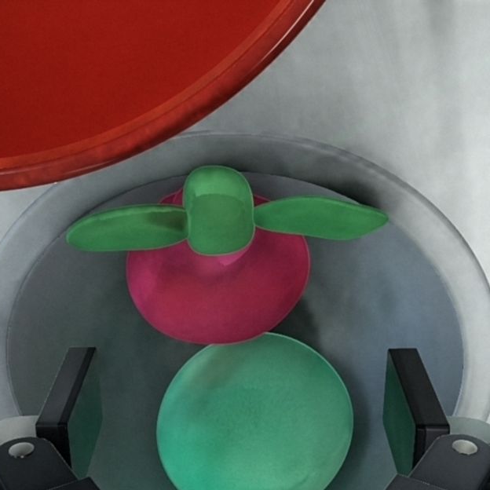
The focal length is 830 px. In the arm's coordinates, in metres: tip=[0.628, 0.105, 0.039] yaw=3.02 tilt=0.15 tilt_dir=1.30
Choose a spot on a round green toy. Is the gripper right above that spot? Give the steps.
Round green toy: at (286, 410)
Where the gripper would land: (246, 278)
Error right in the image ≈ 0.012 m
Error up in the image ≈ -0.043 m
Image right, in the arm's axes = (cos(yaw), sin(yaw)) = (cos(3.02), sin(3.02)) = (-0.993, 0.121)
Image up, in the arm's axes = (-sin(yaw), cos(yaw)) = (-0.121, -0.993)
Move = error right · image right + error up · image up = 0.012 · (-0.993, 0.121) + (-0.043) · (-0.121, -0.993) = (-0.007, 0.044) m
Target = tip + move = (0.628, 0.105) + (-0.007, 0.044) = (0.621, 0.149) m
Length of the move = √((-0.007)² + 0.044²) = 0.045 m
Lined up (within 0.02 m)? 0.045 ≥ 0.02, so no
